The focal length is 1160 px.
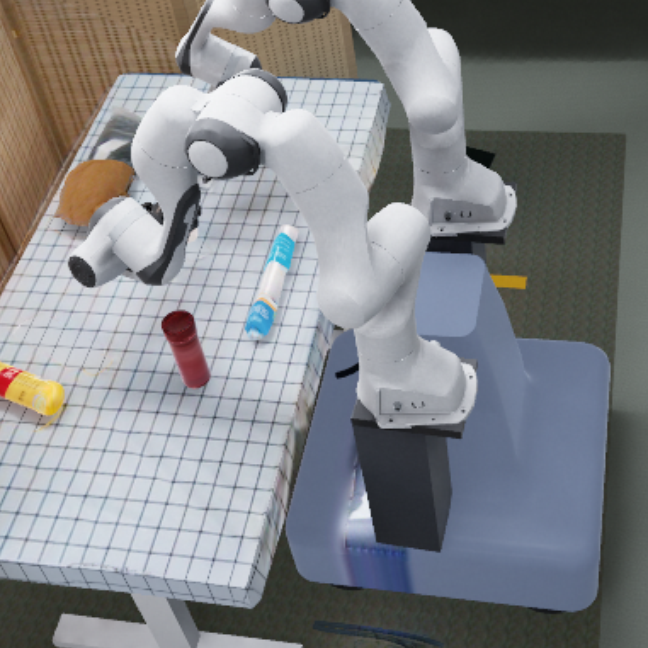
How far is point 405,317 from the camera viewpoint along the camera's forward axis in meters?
1.99

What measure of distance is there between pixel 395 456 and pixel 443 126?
0.63 m

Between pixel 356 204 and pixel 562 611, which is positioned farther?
pixel 562 611

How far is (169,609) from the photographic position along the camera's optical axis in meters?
2.49

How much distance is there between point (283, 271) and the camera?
2.42 m

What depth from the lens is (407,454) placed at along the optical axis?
7.260ft

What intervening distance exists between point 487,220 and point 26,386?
990mm

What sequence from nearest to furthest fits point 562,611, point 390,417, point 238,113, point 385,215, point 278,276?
point 238,113, point 385,215, point 390,417, point 278,276, point 562,611

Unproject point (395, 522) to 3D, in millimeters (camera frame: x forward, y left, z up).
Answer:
(2416, -148, -413)

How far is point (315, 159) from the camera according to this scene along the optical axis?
5.854 feet

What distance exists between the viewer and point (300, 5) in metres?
2.04

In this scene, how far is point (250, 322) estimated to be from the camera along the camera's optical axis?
2.32 m

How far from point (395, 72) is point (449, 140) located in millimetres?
208

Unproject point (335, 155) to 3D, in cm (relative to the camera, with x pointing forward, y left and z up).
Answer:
(180.5, -1.9, 26.3)

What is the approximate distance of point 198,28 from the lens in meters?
2.32

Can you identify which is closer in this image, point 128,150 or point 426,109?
point 426,109

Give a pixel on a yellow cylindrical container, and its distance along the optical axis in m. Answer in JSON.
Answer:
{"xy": [28, 385], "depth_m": 2.248}

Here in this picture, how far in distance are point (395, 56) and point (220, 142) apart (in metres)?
0.53
